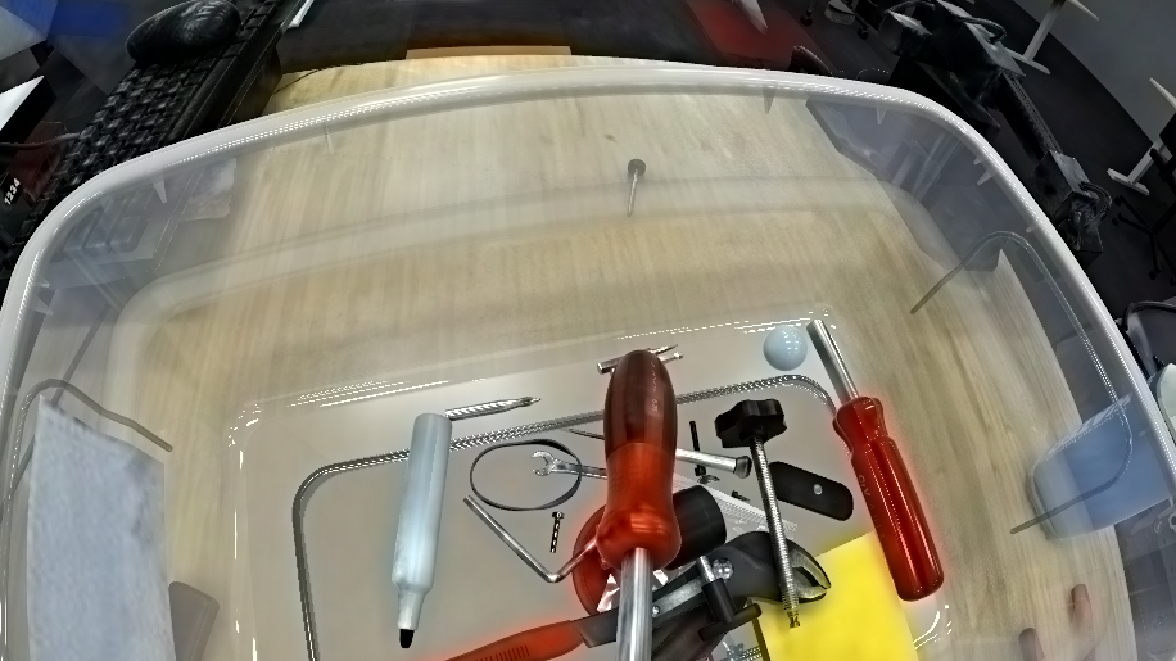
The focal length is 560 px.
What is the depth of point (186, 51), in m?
0.318
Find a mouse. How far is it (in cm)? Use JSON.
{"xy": [145, 45], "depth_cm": 30.5}
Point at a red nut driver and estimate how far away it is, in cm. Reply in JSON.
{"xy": [859, 412], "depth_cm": 24.1}
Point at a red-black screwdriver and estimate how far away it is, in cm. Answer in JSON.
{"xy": [641, 437], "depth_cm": 20.7}
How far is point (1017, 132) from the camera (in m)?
0.252
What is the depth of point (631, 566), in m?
0.171
